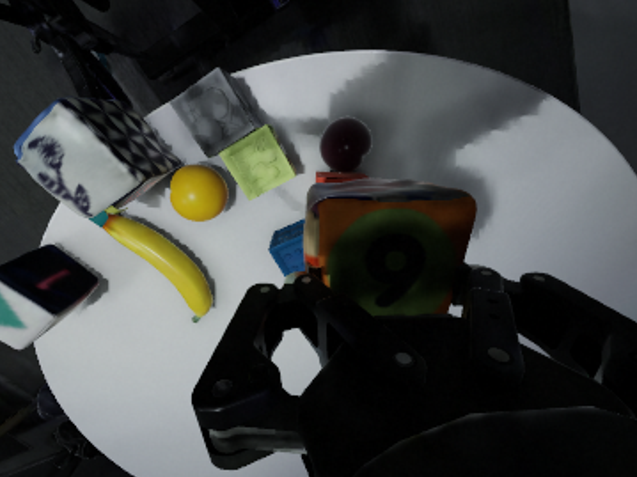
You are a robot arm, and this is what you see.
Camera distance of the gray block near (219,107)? 22.7 cm.
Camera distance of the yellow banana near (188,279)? 32.2 cm.
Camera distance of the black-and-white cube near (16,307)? 27.4 cm.
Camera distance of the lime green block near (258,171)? 25.3 cm.
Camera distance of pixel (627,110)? 83.4 cm.
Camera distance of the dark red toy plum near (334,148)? 25.3 cm.
